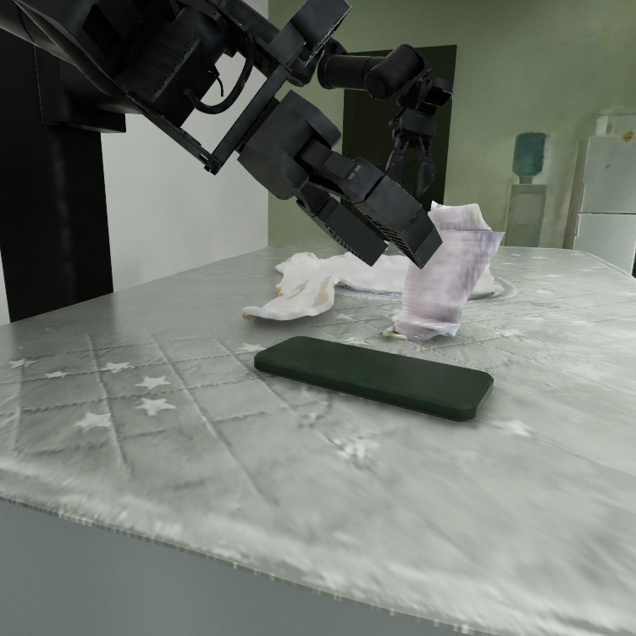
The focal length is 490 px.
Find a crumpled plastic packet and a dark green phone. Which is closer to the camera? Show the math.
Crumpled plastic packet: pixel (476, 246), depth ≈ 42.4 cm
Dark green phone: pixel (380, 383), depth ≈ 30.6 cm
Comparison: 30.6 < 42.4
Closer: dark green phone
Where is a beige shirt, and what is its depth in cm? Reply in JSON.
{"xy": [299, 271], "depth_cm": 74.1}
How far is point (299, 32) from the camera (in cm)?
38.6
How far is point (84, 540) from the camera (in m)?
0.205
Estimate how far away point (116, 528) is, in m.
0.190
